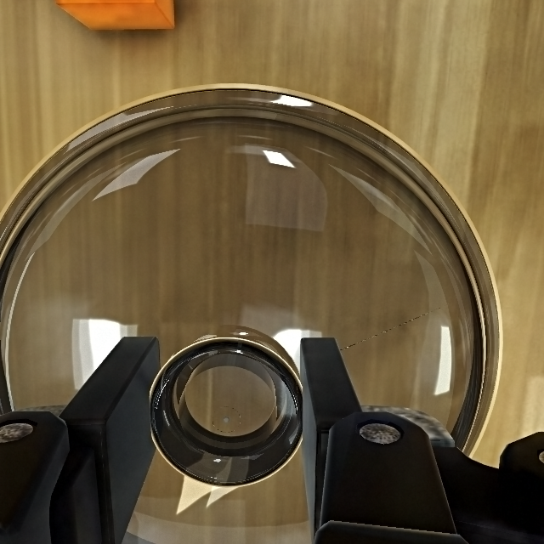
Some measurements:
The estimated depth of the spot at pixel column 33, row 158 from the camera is 16.4 cm.
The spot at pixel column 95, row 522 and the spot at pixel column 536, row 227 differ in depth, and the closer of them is the spot at pixel column 95, row 522.
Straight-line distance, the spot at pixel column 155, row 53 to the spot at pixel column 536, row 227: 13.1 cm.
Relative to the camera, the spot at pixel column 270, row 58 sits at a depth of 15.7 cm.
